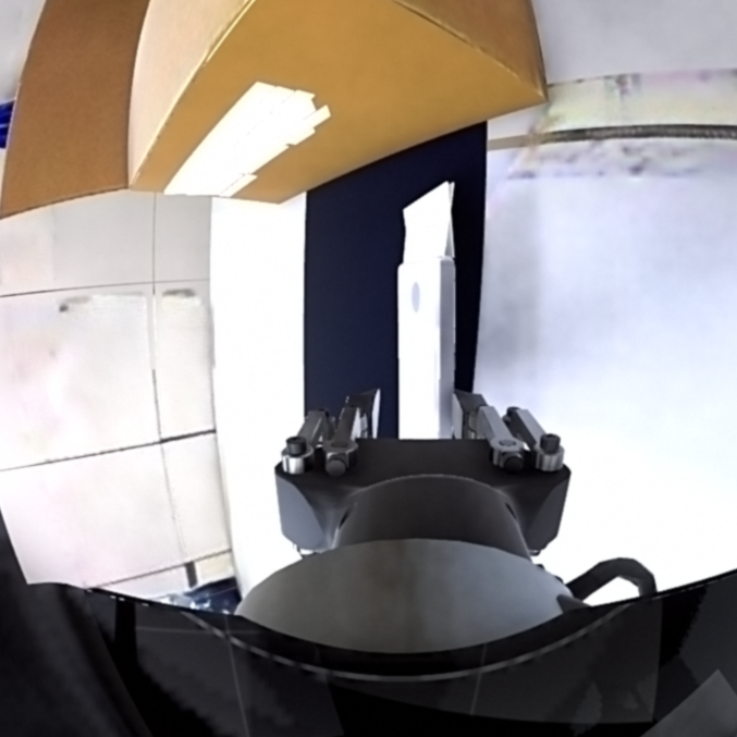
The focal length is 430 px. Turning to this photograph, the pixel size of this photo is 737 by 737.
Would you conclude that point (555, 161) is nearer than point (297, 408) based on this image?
Yes

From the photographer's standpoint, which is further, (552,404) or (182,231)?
(182,231)

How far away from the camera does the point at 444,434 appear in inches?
8.55

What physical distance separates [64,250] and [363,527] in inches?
23.83

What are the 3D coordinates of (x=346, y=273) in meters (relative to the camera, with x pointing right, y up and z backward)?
(-0.017, 0.075, -0.333)

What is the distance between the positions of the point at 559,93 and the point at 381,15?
0.352 ft

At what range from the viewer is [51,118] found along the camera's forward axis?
28.2 centimetres

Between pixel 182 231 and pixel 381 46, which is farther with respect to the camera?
pixel 182 231

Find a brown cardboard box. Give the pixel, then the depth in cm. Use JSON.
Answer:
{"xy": [93, 118], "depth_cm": 29.6}

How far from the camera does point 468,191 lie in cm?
22.8

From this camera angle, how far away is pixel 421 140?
24.8 centimetres

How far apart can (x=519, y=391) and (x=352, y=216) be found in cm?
18.9

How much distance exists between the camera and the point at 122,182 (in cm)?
31.7

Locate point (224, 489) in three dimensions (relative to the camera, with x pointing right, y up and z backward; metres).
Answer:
(-0.253, -0.212, -0.703)

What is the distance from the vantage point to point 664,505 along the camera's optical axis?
15.8 cm

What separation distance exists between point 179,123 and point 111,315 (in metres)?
0.432

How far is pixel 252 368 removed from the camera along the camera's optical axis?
517mm

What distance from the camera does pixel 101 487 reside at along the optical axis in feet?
1.876
